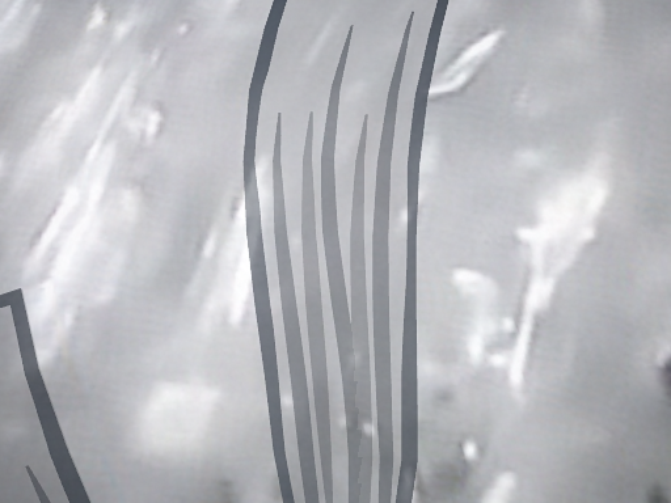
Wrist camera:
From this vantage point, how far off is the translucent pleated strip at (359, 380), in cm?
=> Around 9.7 centimeters.
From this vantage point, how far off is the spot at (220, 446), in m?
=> Around 0.102 meters.
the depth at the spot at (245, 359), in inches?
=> Around 4.1 inches.
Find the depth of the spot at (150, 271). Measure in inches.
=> Around 4.1 inches.
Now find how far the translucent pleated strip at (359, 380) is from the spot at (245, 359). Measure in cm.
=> Around 2.2 centimeters.
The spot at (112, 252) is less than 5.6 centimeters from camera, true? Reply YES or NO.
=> NO.
